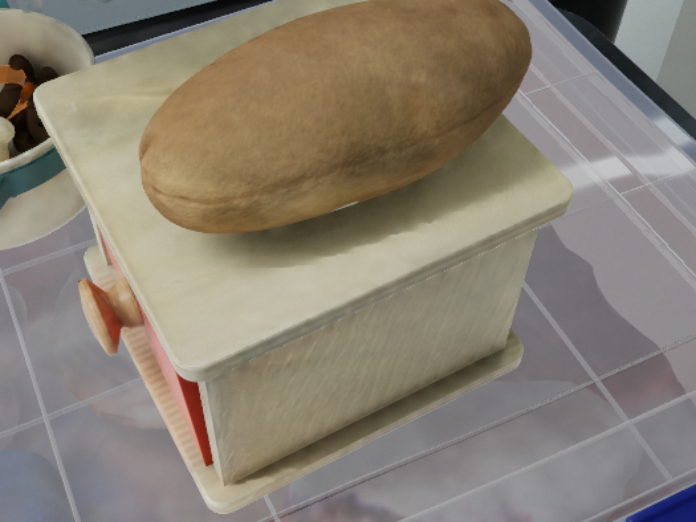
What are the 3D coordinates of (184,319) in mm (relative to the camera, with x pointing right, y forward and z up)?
(-51, 291, -18)

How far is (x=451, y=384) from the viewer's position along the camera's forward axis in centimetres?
39.5

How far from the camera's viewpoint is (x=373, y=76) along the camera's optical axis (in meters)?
0.28

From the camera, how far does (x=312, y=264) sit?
0.31 metres

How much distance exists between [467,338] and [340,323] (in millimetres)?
80

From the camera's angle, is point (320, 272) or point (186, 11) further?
point (186, 11)

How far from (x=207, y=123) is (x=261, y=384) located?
0.10m

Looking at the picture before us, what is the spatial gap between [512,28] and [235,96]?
9.7 centimetres

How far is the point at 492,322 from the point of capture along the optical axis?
38.3 cm

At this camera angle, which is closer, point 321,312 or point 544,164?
point 321,312

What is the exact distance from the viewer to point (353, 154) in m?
0.28

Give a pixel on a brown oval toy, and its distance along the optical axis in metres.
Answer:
(371, 102), 0.280 metres

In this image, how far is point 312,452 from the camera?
0.37 meters

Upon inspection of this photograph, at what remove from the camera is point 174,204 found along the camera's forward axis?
272mm

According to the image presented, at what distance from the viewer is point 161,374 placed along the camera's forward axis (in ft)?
1.29

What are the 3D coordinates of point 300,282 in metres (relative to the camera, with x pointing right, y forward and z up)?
(-0.015, 0.301, -0.007)

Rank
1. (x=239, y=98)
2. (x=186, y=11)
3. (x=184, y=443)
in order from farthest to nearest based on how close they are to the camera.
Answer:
1. (x=186, y=11)
2. (x=184, y=443)
3. (x=239, y=98)

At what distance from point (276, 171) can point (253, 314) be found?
4.8 centimetres
